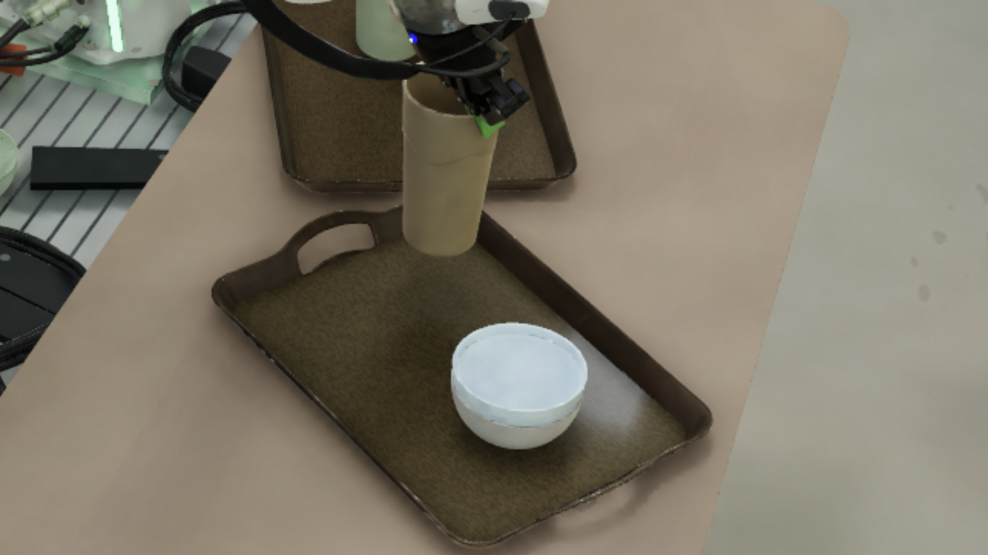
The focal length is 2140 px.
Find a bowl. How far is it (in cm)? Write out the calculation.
Location: (517, 364)
Edge pixels: (452, 374), (587, 374)
Size in pixels = 587 - 452 = 135 px
Real size ≈ 11.5 cm
Distance = focal length × real size / size in pixels = 2140 × 11.5 / 135 = 182.3 cm
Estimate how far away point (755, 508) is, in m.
3.122
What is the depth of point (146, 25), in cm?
236.3
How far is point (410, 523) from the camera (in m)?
1.759
